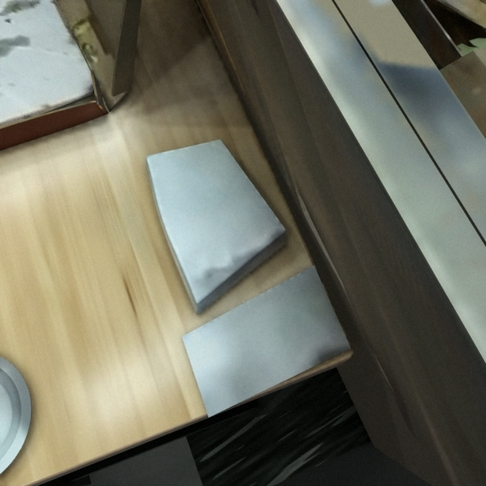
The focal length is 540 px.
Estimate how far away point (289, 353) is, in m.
0.654
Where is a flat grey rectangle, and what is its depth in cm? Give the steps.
Pixel: (229, 355)
Endpoints: (194, 374), (332, 306)
Size in pixels = √((332 − 194)² + (374 − 306)²) = 154 px
True size ≈ 19.1 cm
Distance from the camera = focal length × true size / size in pixels = 540 × 19.1 / 154 = 67.0 cm
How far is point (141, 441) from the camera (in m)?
0.616
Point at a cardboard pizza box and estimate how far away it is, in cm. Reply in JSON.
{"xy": [103, 29], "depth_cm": 79.9}
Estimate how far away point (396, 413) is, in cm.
73.9
